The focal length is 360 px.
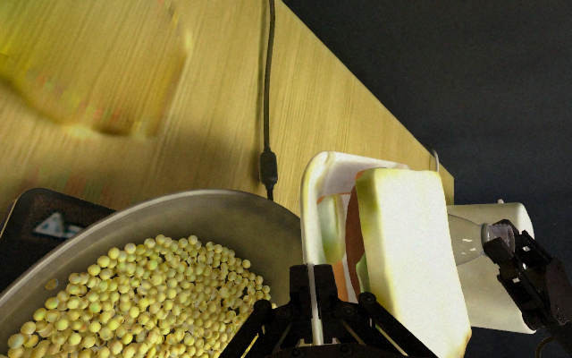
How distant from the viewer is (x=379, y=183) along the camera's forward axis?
0.18 metres

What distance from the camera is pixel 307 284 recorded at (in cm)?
15.6

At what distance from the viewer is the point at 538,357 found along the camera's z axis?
1.199ft

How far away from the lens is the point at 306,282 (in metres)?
0.16

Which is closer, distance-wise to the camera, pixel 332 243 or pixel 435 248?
pixel 332 243

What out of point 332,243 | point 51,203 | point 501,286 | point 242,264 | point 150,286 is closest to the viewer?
point 332,243

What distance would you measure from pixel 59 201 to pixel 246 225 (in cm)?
12.0

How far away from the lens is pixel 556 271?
0.34 meters

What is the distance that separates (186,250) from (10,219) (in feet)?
0.35

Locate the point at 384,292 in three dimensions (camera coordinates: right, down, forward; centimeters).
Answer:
(4.8, 5.5, 17.5)

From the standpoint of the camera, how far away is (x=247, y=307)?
298mm

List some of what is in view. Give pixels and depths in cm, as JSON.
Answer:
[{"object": "metal pot", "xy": [241, 227], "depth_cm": 26.6}, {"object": "black power cord", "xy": [267, 179], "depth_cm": 39.3}]

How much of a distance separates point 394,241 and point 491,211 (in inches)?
24.51

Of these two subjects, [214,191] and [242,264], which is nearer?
[214,191]

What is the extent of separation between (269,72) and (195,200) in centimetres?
26.8

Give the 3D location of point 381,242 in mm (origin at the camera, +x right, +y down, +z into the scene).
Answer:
(47, 31, 177)

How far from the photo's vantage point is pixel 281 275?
30.5 cm

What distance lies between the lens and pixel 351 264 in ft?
0.63
